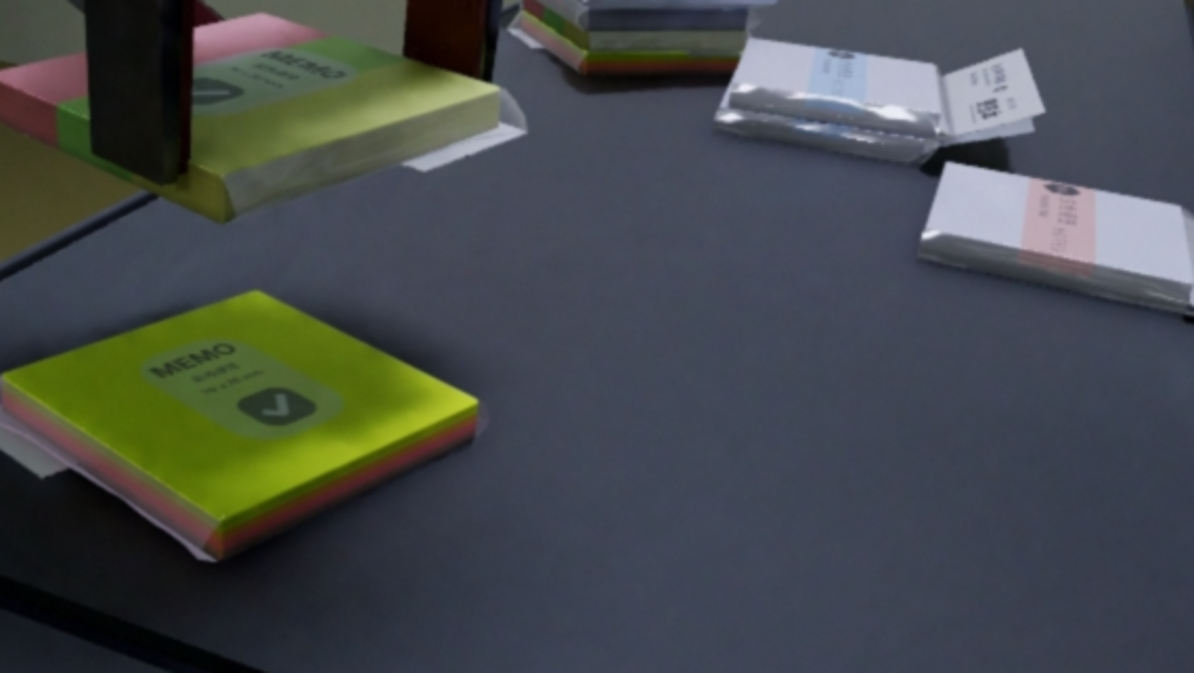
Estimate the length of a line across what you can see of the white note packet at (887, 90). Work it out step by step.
Physical span ≈ 11.3 cm
Edges: (731, 84), (1038, 96)
Span in the image = √((1038 − 731)² + (96 − 84)²) = 307 px
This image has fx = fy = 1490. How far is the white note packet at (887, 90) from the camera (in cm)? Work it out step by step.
Distance from the camera = focal length × physical span ÷ span in the image = 1490 × 11.3 ÷ 307 = 54.8 cm
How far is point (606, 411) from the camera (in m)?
0.363
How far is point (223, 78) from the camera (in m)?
0.314
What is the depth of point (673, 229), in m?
0.482
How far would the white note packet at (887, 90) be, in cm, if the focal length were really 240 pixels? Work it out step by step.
Distance from the camera = focal length × physical span ÷ span in the image = 240 × 11.3 ÷ 307 = 8.8 cm
